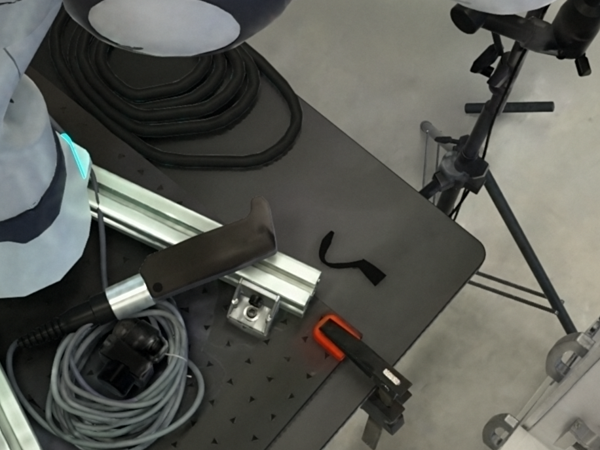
Estimate the distance from the camera to the black handheld cylinder at [176, 260]. Answer in centimeters.

approximately 120 centimetres

Quick one: depth of the gray coiled cable at [67, 358] in centimeters?

approximately 119 centimetres

i need the depth for the surface at [183, 179]
Answer in centimeters.

approximately 132 centimetres

Distance of the surface at [420, 264] from the lens in centimeters?

approximately 130 centimetres

Camera-to-surface at [263, 216] range in centimeters?

approximately 121 centimetres

